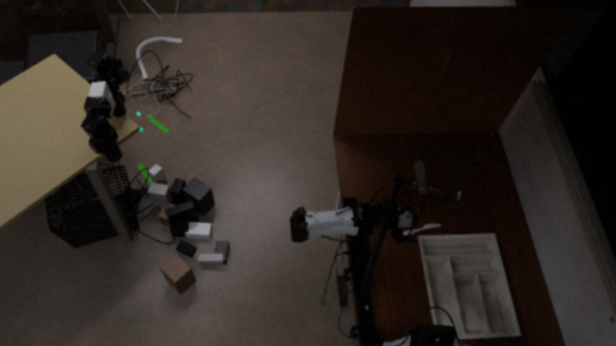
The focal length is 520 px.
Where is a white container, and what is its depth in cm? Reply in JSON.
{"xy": [473, 290], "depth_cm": 211.0}
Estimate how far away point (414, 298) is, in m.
2.087
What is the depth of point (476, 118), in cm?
243.7
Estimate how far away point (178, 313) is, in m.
2.735
